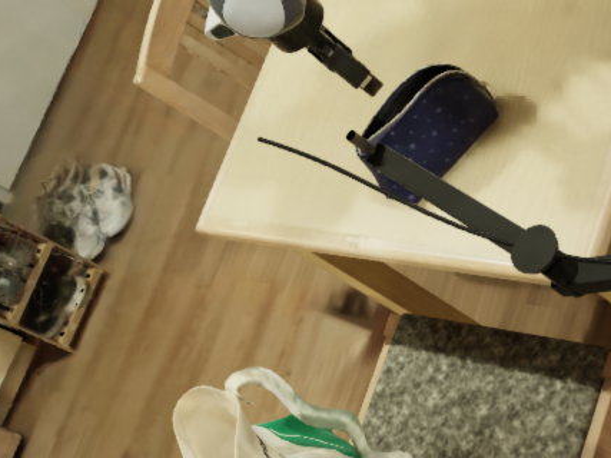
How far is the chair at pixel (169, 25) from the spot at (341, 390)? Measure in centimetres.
95cm
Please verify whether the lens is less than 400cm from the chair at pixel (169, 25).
yes
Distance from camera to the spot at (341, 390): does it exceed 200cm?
yes
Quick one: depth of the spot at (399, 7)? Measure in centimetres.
183cm
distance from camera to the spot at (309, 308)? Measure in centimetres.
283cm
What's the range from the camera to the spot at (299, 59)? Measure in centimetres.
195cm
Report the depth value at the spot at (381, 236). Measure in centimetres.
165cm
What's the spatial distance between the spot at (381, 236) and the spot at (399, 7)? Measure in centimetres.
40cm
